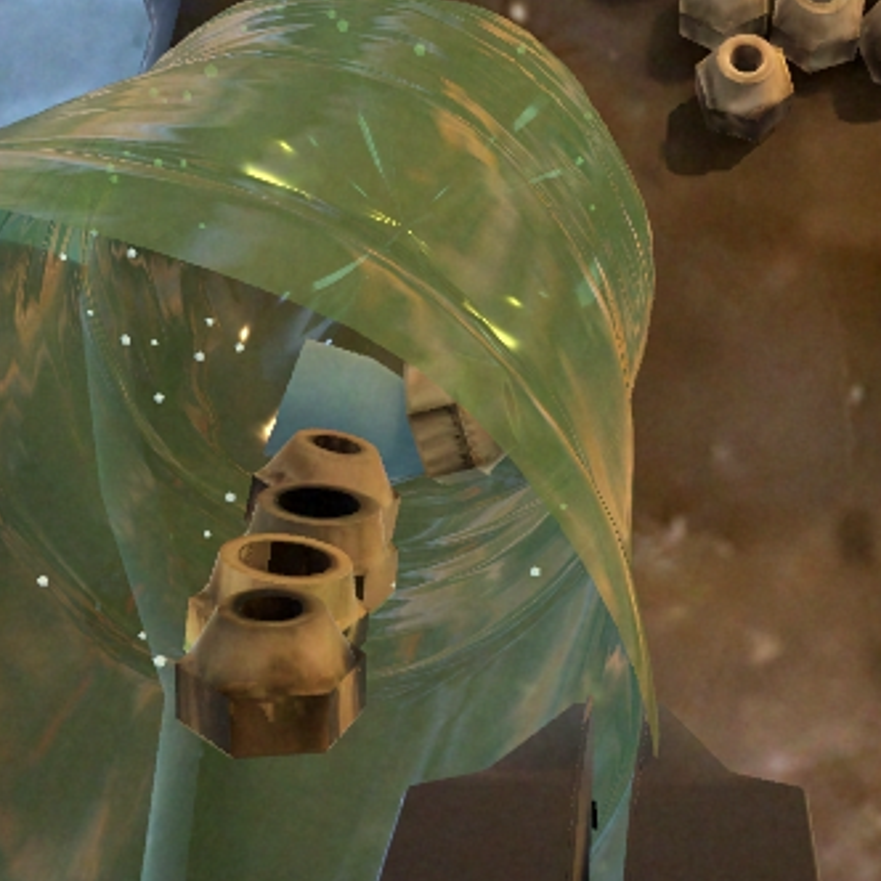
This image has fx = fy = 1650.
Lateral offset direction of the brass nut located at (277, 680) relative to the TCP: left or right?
left
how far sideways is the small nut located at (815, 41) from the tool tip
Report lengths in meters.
0.041 m to the right
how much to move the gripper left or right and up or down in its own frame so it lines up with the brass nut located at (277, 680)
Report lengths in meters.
0.050 m to the left, 0.027 m down
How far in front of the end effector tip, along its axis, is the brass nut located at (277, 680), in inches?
2.9 in
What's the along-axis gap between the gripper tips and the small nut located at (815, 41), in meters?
0.256 m
